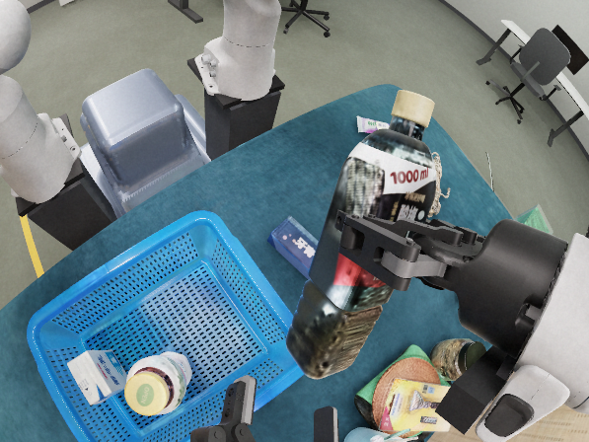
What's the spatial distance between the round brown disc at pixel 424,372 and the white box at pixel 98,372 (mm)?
Around 524 millimetres.
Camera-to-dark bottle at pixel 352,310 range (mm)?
I'd estimate 225 millimetres.
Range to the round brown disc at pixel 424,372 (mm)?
446 millimetres, roughly.
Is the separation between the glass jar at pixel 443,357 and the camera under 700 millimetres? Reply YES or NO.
YES
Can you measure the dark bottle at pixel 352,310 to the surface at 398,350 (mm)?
Around 341 millimetres.
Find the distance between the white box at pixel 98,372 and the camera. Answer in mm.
About 274 millimetres from the camera.
